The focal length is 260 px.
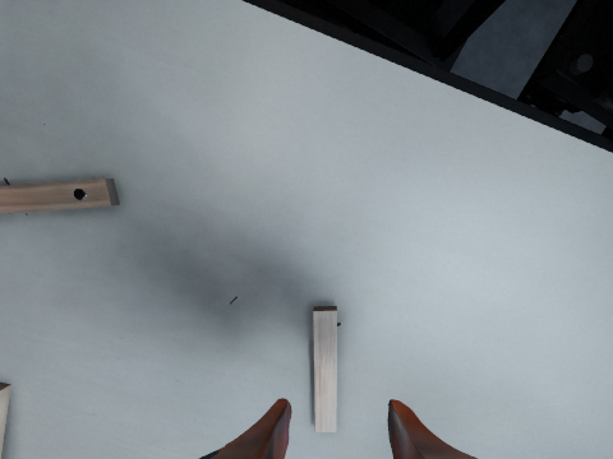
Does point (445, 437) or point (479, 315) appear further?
point (445, 437)

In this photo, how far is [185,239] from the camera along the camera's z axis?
0.19 metres

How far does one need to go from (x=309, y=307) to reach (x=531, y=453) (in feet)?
0.78

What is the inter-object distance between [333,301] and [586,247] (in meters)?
0.19

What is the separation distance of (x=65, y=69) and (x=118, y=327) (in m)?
0.17

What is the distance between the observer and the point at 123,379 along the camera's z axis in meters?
0.22

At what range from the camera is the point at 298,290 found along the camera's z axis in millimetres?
190

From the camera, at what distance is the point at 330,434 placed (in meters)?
0.22

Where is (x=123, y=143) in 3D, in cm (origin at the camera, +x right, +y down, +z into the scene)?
(-11.5, -5.5, 18.1)

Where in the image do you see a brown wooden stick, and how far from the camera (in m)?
(107, 198), 0.182 m

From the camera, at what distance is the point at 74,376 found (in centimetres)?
22.6

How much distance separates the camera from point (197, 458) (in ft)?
0.77

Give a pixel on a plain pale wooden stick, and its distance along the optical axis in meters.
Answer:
(327, 397), 0.199 meters

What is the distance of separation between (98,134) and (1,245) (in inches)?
4.31

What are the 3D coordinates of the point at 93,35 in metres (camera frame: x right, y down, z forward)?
(-0.123, -0.115, 0.168)

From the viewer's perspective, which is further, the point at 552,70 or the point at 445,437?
the point at 445,437

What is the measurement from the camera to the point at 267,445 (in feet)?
0.35

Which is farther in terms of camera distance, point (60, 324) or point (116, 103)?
point (60, 324)

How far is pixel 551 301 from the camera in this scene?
170mm
